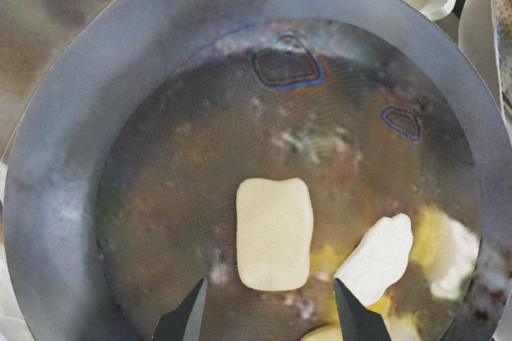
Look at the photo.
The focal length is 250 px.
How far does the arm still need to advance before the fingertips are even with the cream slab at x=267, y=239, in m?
0.03 m

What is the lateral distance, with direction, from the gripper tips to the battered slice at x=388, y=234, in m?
right by 0.08 m

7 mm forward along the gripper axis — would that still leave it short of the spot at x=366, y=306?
yep

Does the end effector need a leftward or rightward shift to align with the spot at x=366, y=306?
right

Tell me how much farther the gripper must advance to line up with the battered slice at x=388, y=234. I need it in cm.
4 cm

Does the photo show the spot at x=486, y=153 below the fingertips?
nope

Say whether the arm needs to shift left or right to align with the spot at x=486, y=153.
right

